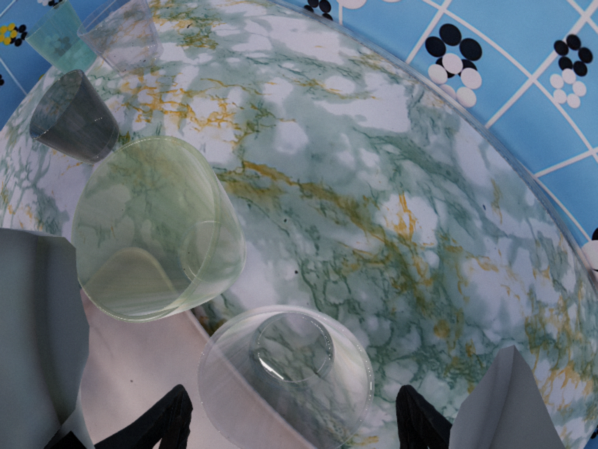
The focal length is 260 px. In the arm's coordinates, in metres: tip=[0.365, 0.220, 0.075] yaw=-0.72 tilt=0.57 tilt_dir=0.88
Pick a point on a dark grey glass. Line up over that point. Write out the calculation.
Dark grey glass: pixel (77, 114)
Where the gripper would land: (296, 364)
Offset right in the picture ≈ -0.176 m
Offset up in the picture ≈ 0.173 m
Picture right, in the arm's axes = (cos(yaw), sin(yaw)) = (cos(-0.72), sin(-0.72)) = (0.752, -0.659)
Picture up, in the arm's axes = (-sin(yaw), cos(yaw)) = (0.659, 0.752)
Move = offset right × picture right + offset up × picture up = -0.176 × (0.752, -0.659) + 0.173 × (0.659, 0.752) = (-0.018, 0.246) m
Goal = tip + move = (0.365, 0.220) + (-0.018, 0.246) = (0.347, 0.466) m
Distance to move = √((-0.018)² + 0.246²) = 0.247 m
Already lined up (within 0.02 m)? 0.247 ≥ 0.02, so no
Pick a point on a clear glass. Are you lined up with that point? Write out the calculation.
Clear glass: pixel (321, 375)
Where the gripper would land: (296, 364)
Offset right in the picture ≈ 0.016 m
Offset up in the picture ≈ -0.008 m
Picture right, in the arm's axes = (cos(yaw), sin(yaw)) = (cos(-0.72), sin(-0.72)) = (0.752, -0.659)
Picture up, in the arm's axes = (-sin(yaw), cos(yaw)) = (0.659, 0.752)
Move = offset right × picture right + offset up × picture up = 0.016 × (0.752, -0.659) + (-0.008) × (0.659, 0.752) = (0.007, -0.017) m
Goal = tip + move = (0.365, 0.220) + (0.007, -0.017) = (0.372, 0.203) m
Distance to move = √(0.007² + (-0.017)²) = 0.018 m
Lined up (within 0.02 m)? 0.018 < 0.02, so yes
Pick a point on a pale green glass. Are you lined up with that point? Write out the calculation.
Pale green glass: pixel (135, 237)
Where the gripper would land: (296, 364)
Offset right in the picture ≈ -0.094 m
Offset up in the picture ≈ 0.077 m
Picture right, in the arm's axes = (cos(yaw), sin(yaw)) = (cos(-0.72), sin(-0.72)) = (0.752, -0.659)
Picture up, in the arm's axes = (-sin(yaw), cos(yaw)) = (0.659, 0.752)
Move = offset right × picture right + offset up × picture up = -0.094 × (0.752, -0.659) + 0.077 × (0.659, 0.752) = (-0.020, 0.120) m
Goal = tip + move = (0.365, 0.220) + (-0.020, 0.120) = (0.345, 0.340) m
Distance to move = √((-0.020)² + 0.120²) = 0.122 m
Lined up (within 0.02 m)? 0.122 ≥ 0.02, so no
